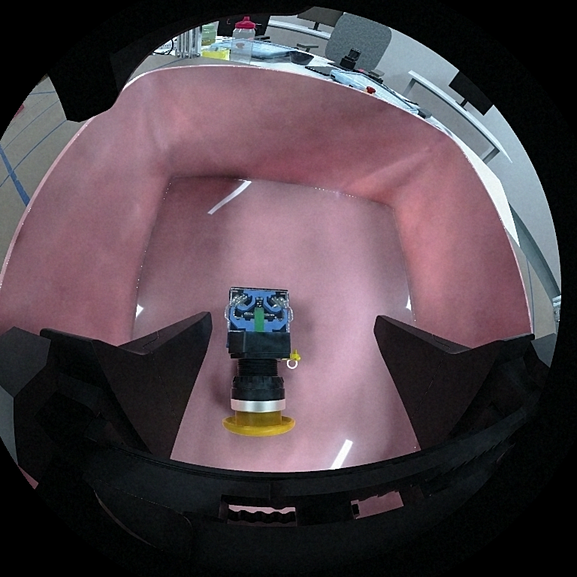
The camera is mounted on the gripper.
Compared with the jaws, is pixel (266, 75) on the left or the right? Tell me briefly.
Answer:
It's left for pixel (266, 75).
How far is pixel (266, 75) from me, looking through this camera? Answer in inches. Tell me briefly.
Answer:
It's 3.6 in away.
As seen by the hand camera, should the hand move up or down to line up on pixel (266, 75)? Tell me briefly.
Answer:
Move the hand up.
Which direction and how far sideways to align the fingertips with pixel (210, 69)? Answer in inches. Tell me briefly.
Answer:
Should be 2.0 in left.
For pixel (170, 84), what's the left/right correction for the gripper? Answer in inches. Tell me briefly.
Answer:
Estimate: 3.1 in left.
Report the distance pixel (210, 69) lies ahead of the fingertips along the gripper's heading. Answer in inches. Tell me briefly.
Answer:
That'd be 1.1 in.
